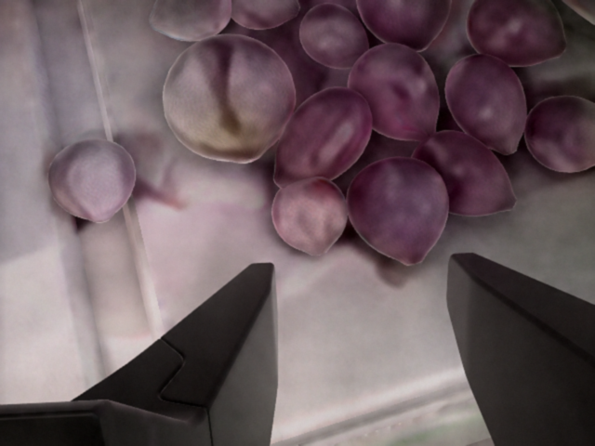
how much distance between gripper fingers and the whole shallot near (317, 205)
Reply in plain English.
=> Distance from the fingertips to the whole shallot near (317, 205): 4.9 cm.
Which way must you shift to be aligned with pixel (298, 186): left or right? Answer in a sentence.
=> The lateral correction needed for pixel (298, 186) is to the left.
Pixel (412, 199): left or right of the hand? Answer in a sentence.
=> In the photo, pixel (412, 199) is found to the right of the gripper.
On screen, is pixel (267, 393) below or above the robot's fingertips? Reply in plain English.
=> Pixel (267, 393) appears below the robot's fingertips in the picture.
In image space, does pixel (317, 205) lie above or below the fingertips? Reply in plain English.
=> Pixel (317, 205) appears above the fingertips in the image.
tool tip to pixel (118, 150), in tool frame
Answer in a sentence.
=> The arm brings its fingertips to pixel (118, 150) by translating the gripper 5.7 cm left, 0.7 cm up and 6.1 cm forward.
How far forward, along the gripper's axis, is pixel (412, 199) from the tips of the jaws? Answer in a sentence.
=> The axial distance from the jaws to pixel (412, 199) is 4.4 cm.
